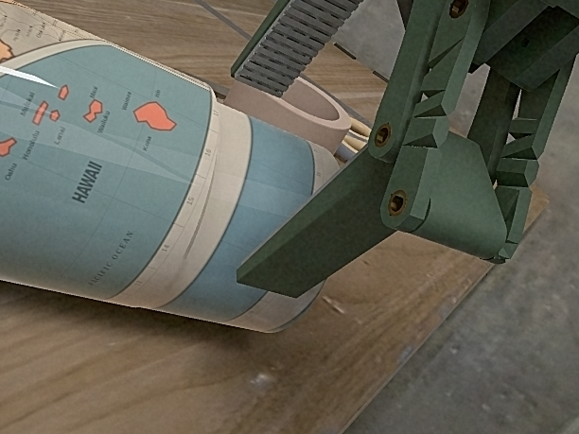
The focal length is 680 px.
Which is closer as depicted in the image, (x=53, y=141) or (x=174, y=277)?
(x=53, y=141)

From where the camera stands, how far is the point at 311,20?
24.7 cm

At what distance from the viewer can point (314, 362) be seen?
296 mm

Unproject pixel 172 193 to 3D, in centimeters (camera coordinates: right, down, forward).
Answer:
(-3.7, -0.8, 21.1)

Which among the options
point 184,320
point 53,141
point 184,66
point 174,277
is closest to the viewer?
point 53,141

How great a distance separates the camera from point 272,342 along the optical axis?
0.29 meters

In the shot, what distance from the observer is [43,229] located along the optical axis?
0.652ft

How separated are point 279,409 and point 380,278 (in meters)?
0.15

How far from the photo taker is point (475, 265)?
1.609 feet

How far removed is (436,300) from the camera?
41.0cm

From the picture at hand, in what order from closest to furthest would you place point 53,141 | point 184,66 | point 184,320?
point 53,141
point 184,320
point 184,66

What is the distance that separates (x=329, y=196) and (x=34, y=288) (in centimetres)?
12.4

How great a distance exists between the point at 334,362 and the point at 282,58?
13.5 cm

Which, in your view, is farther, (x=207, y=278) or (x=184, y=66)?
(x=184, y=66)

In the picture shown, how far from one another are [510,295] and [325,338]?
0.58m

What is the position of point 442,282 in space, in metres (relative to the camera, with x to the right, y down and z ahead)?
(0.097, 0.041, 0.436)

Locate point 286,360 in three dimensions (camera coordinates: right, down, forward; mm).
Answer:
(-2, 60, 287)

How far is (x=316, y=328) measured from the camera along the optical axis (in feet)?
1.04

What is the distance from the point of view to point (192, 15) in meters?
0.66

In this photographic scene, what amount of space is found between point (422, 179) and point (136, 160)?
9.7 cm

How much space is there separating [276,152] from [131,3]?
40.4 centimetres

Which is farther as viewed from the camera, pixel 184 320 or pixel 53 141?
pixel 184 320

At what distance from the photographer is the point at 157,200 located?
0.21 metres
